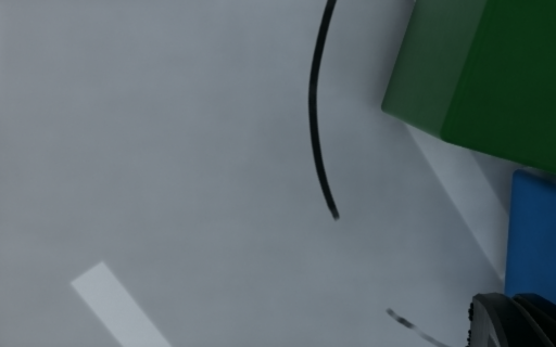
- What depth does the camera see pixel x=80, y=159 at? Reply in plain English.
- The z-distance from the camera to pixel x=80, y=159 is 144 millimetres.
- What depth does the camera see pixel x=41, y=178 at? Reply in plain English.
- The z-distance from the camera to pixel x=41, y=178 is 145 millimetres.
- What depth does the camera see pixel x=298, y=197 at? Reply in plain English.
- The z-distance from the camera to pixel x=298, y=197 is 149 millimetres.
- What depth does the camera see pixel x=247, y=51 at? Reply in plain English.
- The z-distance from the camera to pixel x=247, y=51 is 140 millimetres.
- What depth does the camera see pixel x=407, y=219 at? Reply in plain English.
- The z-distance from the camera to pixel x=407, y=219 is 152 millimetres.
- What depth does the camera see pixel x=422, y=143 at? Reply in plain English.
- The z-distance from the camera to pixel x=422, y=143 is 148 millimetres.
